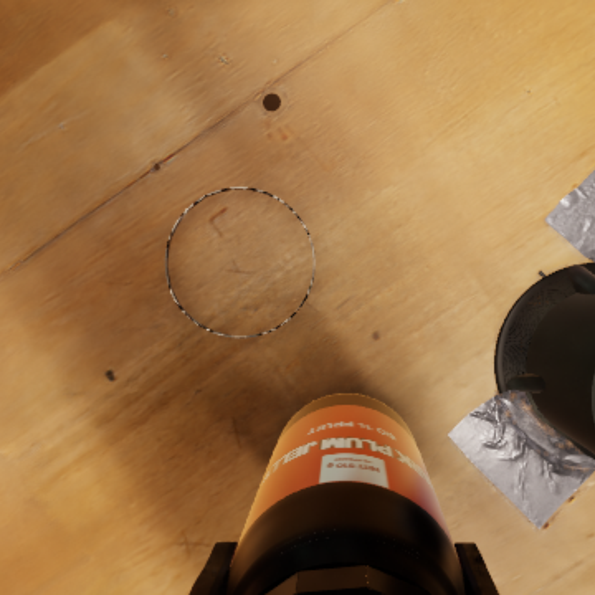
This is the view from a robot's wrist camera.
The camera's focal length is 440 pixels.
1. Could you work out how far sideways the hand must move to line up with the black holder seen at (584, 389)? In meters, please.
Right 0.09 meters
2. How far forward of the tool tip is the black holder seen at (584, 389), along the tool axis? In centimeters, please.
2 centimeters
